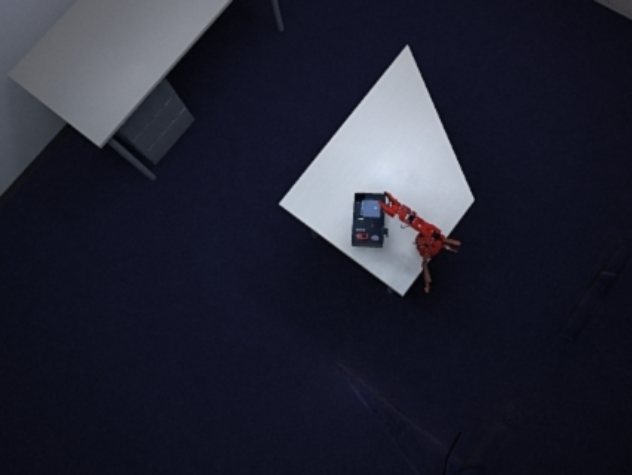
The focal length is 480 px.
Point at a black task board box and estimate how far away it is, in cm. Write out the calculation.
Location: (371, 211)
Opposite edges: (370, 192), (370, 247)
Span in the image = 247 − 192 = 55 px
True span ≈ 27.3 cm
Distance from the camera = focal length × true span / span in the image = 480 × 27.3 / 55 = 238.3 cm
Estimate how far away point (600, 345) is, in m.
2.841
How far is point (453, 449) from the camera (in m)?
2.783
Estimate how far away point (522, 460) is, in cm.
273.3
